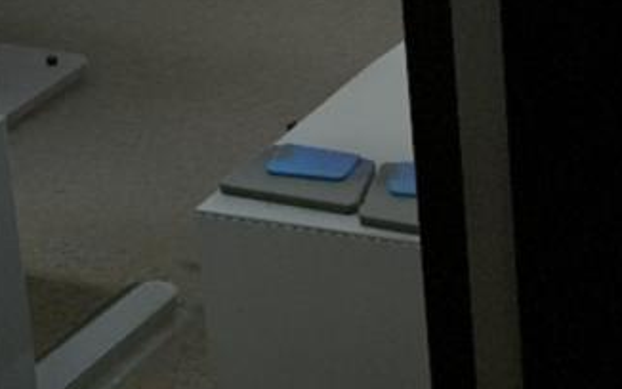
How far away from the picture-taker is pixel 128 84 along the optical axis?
5.049 m

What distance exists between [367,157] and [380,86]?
205 mm

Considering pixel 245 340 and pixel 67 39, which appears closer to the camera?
pixel 245 340

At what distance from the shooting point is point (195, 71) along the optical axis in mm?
5076

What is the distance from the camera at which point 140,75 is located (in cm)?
507.9

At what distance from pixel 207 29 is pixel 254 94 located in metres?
0.273

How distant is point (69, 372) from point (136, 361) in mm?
111

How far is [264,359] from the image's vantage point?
155.05 inches

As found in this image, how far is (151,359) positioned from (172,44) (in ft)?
3.335

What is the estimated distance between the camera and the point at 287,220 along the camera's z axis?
151.65 inches

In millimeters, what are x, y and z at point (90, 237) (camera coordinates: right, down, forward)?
(-284, 55, 4583)

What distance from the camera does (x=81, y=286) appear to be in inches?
175.18

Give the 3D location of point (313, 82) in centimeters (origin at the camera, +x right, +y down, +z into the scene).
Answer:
(0.4, -15.8, 500.2)

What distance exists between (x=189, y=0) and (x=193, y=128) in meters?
0.494

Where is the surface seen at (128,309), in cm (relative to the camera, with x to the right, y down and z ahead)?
(-22.1, 14.0, 430.5)

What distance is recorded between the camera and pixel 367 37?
5145mm

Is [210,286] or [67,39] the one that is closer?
[210,286]

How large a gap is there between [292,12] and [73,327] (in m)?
1.043

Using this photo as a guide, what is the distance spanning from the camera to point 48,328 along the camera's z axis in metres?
4.348

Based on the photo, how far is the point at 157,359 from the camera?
13.939 ft
